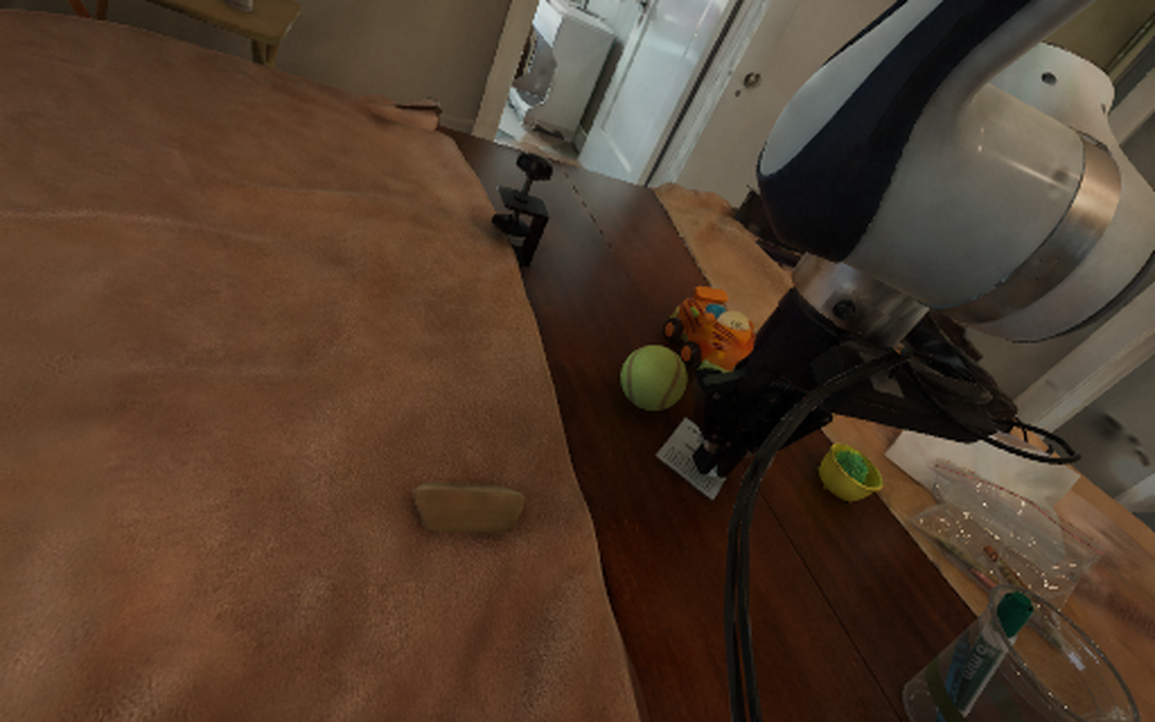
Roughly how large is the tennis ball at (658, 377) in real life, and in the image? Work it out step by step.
Physical size ≈ 6.3 cm
Edge pixels: (620, 377), (688, 377)
Apparent size = 688 − 620 = 68 px
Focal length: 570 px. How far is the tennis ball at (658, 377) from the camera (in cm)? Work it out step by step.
Depth = focal length × physical size ÷ apparent size = 570 × 6.3 ÷ 68 = 52.8 cm
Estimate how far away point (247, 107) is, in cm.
70.0
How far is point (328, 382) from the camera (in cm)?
42.0
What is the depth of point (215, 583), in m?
0.295
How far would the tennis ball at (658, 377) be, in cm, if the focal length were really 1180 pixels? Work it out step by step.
Depth = focal length × physical size ÷ apparent size = 1180 × 6.3 ÷ 68 = 109.3 cm
